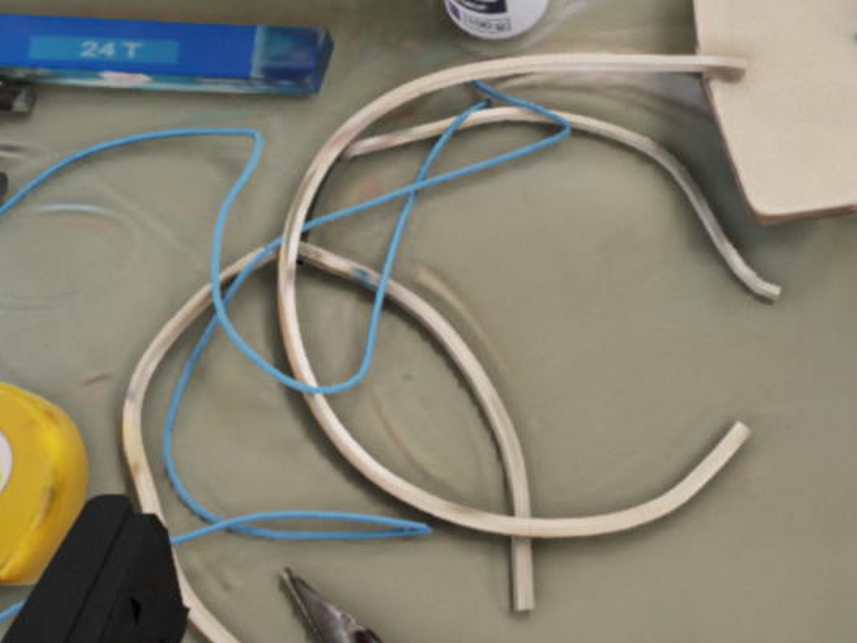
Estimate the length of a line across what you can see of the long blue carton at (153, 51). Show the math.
Real span: about 3.2 cm
Opposite edges: (152, 89), (155, 20)
Apparent span = sqrt((155 - 152)^2 + (89 - 20)^2) = 69 px
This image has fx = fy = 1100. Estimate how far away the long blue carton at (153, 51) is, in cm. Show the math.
Depth = focal length * real span / apparent span = 1100 * 3.2 / 69 = 51.0 cm
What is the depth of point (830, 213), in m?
0.466
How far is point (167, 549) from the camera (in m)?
0.095
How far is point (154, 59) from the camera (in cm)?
51.3
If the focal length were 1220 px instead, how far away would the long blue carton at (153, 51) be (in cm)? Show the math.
Depth = focal length * real span / apparent span = 1220 * 3.2 / 69 = 56.6 cm
